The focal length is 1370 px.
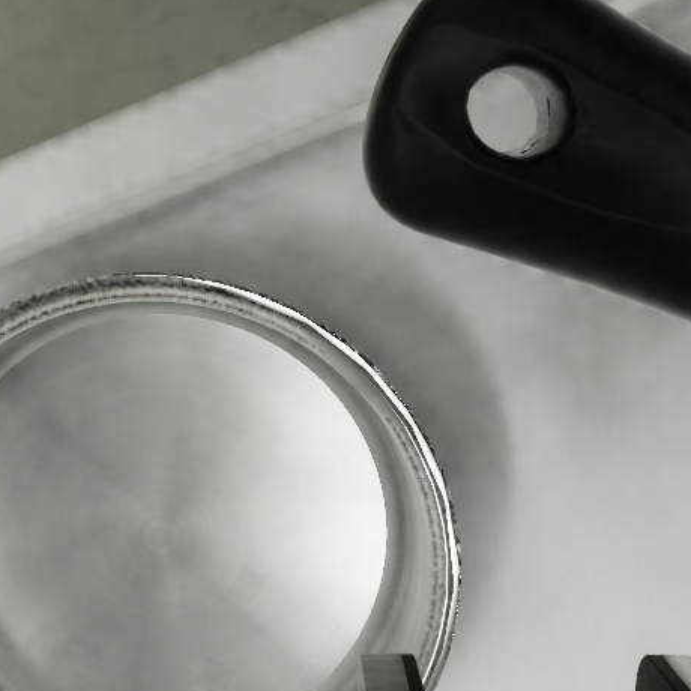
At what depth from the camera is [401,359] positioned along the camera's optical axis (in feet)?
0.783

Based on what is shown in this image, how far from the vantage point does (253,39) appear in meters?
0.947

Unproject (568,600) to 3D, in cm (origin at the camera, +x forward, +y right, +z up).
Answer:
(24.8, 4.0, -4.6)

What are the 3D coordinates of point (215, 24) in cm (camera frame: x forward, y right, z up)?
(94.4, -8.9, 21.6)

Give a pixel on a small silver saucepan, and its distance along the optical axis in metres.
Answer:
(218, 544), 0.240 metres

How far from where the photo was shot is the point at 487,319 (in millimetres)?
239

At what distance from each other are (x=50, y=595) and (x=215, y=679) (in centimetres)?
3.4

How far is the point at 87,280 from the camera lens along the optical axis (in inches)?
8.15

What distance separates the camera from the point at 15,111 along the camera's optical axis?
0.944 meters

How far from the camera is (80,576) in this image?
23.9cm

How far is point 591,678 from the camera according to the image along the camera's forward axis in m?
0.250

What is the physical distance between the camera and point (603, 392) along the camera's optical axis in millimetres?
242
